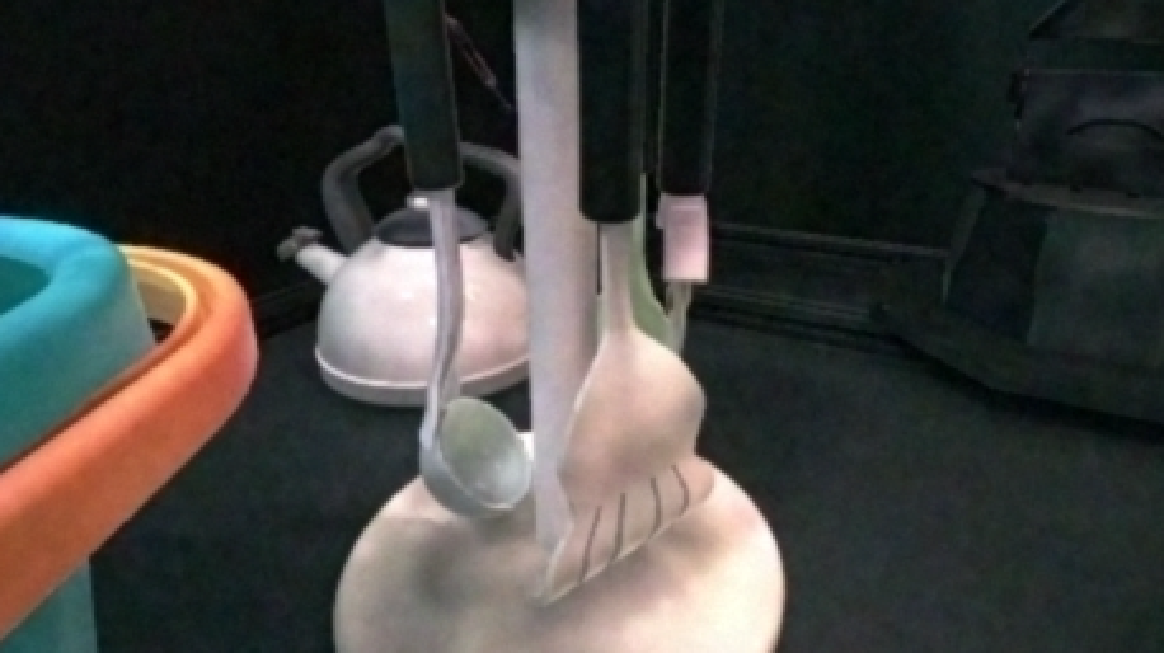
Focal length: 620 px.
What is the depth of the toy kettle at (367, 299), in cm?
30.3
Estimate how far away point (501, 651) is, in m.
0.160
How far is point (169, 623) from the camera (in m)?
0.179
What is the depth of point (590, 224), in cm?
15.9
